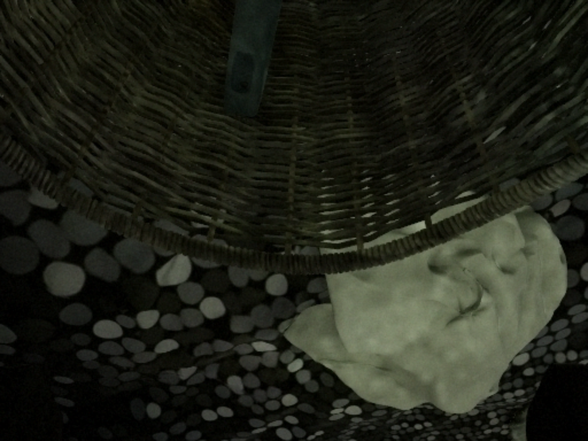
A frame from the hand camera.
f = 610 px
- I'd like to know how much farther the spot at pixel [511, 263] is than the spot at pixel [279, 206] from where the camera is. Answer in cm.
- That's about 22.3 centimetres.
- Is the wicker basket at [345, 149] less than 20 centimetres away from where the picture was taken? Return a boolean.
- false
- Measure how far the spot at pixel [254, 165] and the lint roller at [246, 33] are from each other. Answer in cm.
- It's about 6.8 centimetres.
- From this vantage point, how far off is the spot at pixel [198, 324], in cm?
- Roughly 68.9 centimetres from the viewpoint.
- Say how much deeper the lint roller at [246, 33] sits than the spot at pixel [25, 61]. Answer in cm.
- The lint roller at [246, 33] is 5.2 centimetres farther back.
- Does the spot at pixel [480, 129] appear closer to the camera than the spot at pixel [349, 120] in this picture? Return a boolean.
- true
